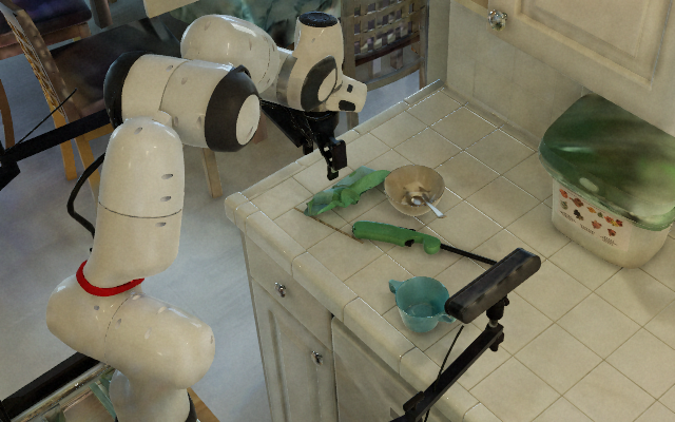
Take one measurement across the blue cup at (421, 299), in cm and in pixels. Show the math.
Physical size ≈ 9.9 cm
Edge pixels: (414, 277), (432, 328)
Apparent size = √((432 - 414)² + (328 - 277)²) = 54 px
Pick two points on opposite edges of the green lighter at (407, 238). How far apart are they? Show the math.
Physical size ≈ 26.2 cm
Edge pixels: (352, 226), (480, 255)
Apparent size = √((480 - 352)² + (255 - 226)²) = 131 px
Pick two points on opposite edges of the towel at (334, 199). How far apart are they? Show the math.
Physical size ≈ 19.7 cm
Edge pixels: (307, 216), (383, 169)
Apparent size = √((383 - 307)² + (216 - 169)²) = 89 px
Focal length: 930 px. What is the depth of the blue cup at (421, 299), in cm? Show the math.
Distance from the camera = focal length × physical size / apparent size = 930 × 9.9 / 54 = 170.5 cm
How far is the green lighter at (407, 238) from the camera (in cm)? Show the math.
Distance from the camera = focal length × physical size / apparent size = 930 × 26.2 / 131 = 186.0 cm
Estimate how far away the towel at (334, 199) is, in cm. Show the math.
Distance from the camera = focal length × physical size / apparent size = 930 × 19.7 / 89 = 205.9 cm
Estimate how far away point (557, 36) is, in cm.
141.3
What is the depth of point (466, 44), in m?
2.08
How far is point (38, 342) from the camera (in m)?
2.87
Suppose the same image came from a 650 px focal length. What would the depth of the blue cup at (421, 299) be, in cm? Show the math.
Distance from the camera = focal length × physical size / apparent size = 650 × 9.9 / 54 = 119.2 cm
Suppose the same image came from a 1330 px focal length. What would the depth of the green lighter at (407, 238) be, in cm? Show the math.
Distance from the camera = focal length × physical size / apparent size = 1330 × 26.2 / 131 = 266.0 cm
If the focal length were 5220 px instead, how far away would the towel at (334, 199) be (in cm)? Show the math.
Distance from the camera = focal length × physical size / apparent size = 5220 × 19.7 / 89 = 1155.4 cm
